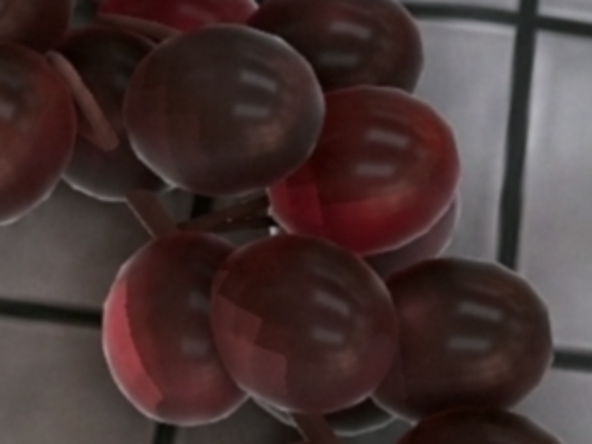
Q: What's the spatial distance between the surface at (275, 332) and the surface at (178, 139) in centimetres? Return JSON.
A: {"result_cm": 2.4}
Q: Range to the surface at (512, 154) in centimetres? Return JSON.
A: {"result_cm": 40.7}
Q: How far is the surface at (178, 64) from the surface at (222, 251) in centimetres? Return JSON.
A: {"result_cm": 2.3}
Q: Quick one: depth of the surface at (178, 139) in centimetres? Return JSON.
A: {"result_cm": 36.2}
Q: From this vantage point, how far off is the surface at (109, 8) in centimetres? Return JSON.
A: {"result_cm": 40.1}
